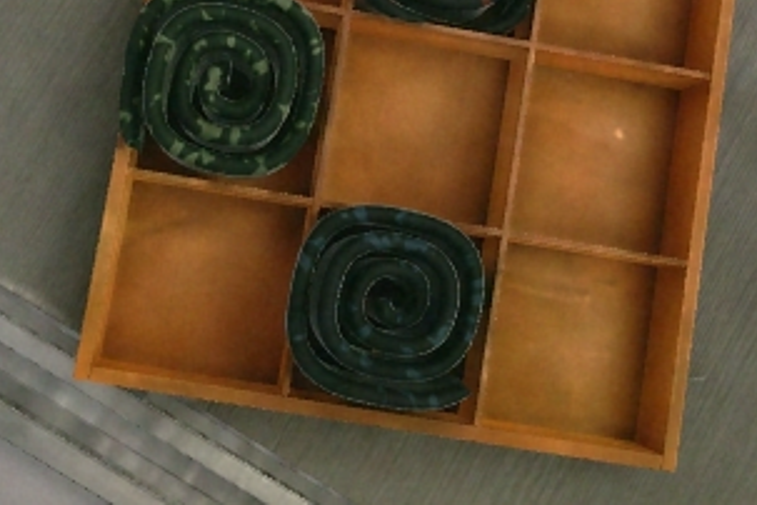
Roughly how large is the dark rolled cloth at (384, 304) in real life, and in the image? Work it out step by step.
True size ≈ 8.2 cm
Edges: (371, 404), (397, 207)
Apparent size = √((397 - 371)² + (404 - 207)²) = 199 px
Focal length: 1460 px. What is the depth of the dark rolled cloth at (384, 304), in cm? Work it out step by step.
Depth = focal length × true size / apparent size = 1460 × 8.2 / 199 = 60.2 cm
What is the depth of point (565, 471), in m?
0.675
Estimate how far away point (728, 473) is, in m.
0.683
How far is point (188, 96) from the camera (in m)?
0.622
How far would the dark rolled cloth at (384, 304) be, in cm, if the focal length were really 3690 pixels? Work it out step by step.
Depth = focal length × true size / apparent size = 3690 × 8.2 / 199 = 152.1 cm
